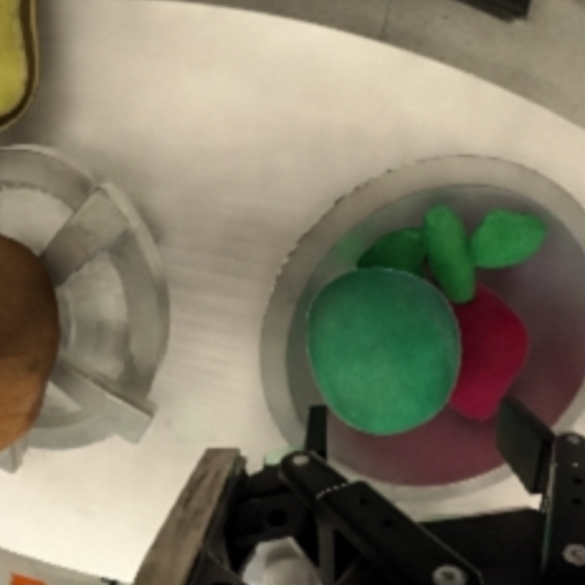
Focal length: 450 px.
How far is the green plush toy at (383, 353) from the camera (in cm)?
17.1
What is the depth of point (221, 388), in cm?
18.1
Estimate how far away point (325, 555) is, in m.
0.100
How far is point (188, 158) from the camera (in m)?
0.139
